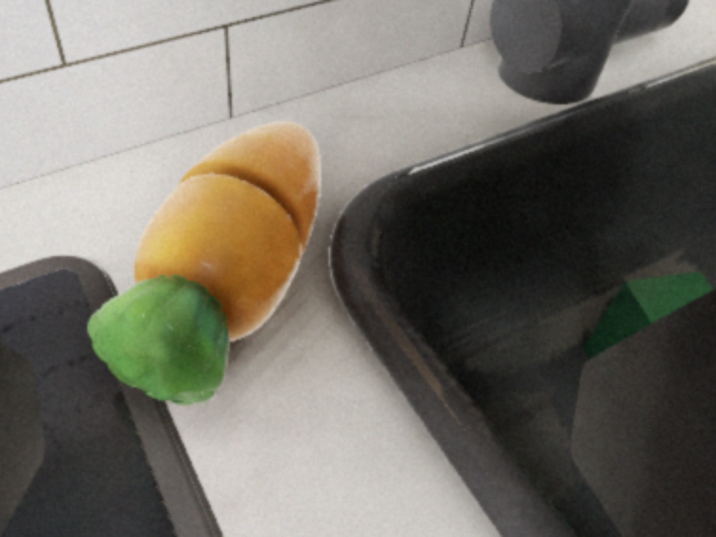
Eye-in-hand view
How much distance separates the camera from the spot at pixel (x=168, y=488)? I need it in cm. ~13.7 cm
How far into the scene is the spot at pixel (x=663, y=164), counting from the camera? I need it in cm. ~26.7 cm
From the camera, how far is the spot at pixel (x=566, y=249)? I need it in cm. ~26.3 cm
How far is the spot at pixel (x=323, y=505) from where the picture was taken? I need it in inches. ~5.6 in
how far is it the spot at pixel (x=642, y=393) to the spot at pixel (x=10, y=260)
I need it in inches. ~6.5 in
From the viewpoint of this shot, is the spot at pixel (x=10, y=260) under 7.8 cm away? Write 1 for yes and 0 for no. 0
